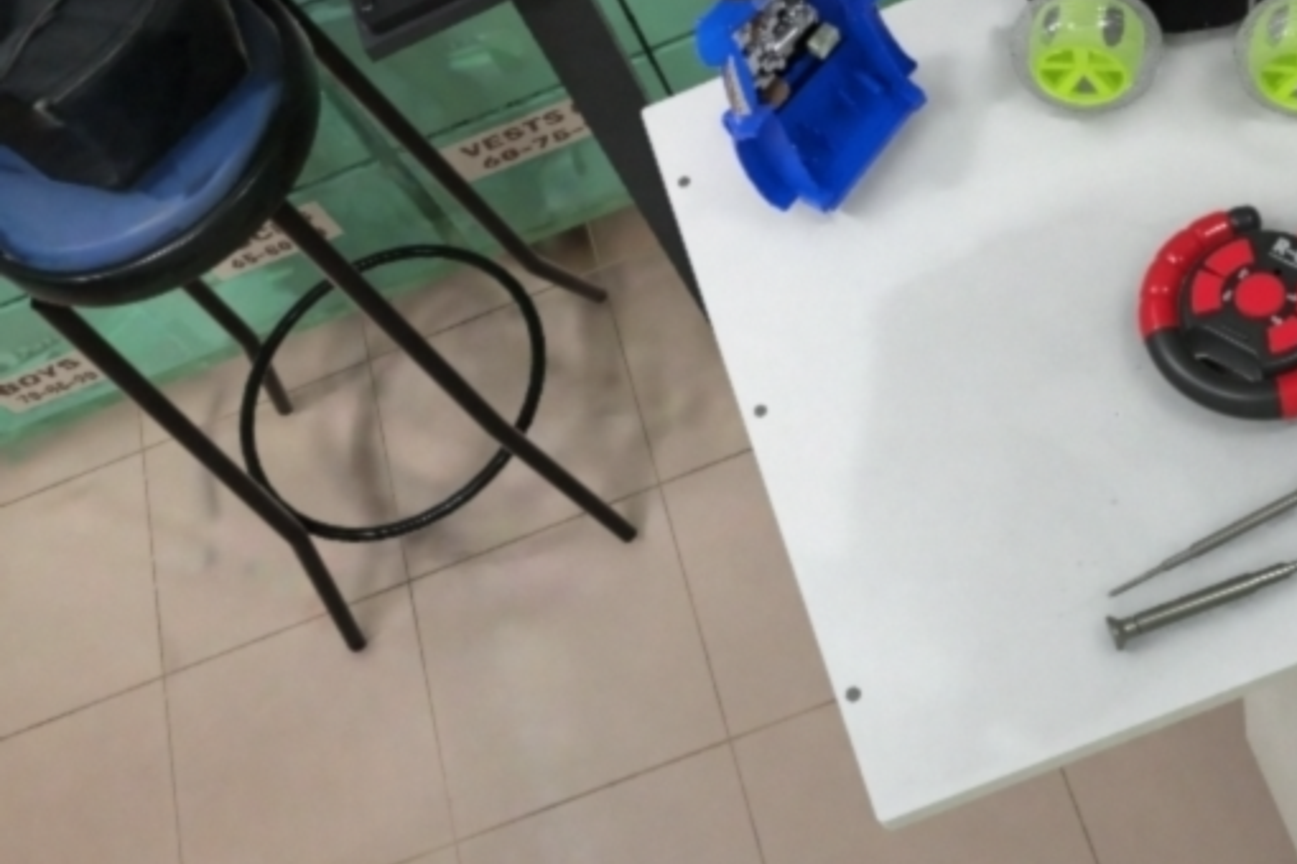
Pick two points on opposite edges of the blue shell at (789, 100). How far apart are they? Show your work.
Actual size ≈ 10.4 cm
Edges: (721, 123), (914, 59)
Size in pixels = √((914 − 721)² + (123 − 59)²) = 203 px
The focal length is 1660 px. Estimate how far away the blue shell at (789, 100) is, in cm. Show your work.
Distance = focal length × actual size / size in pixels = 1660 × 10.4 / 203 = 85.0 cm
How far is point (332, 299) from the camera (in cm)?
206.2
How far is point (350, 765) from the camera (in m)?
1.824
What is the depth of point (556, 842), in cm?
172.8
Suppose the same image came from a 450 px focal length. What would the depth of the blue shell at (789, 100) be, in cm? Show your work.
Distance = focal length × actual size / size in pixels = 450 × 10.4 / 203 = 23.1 cm
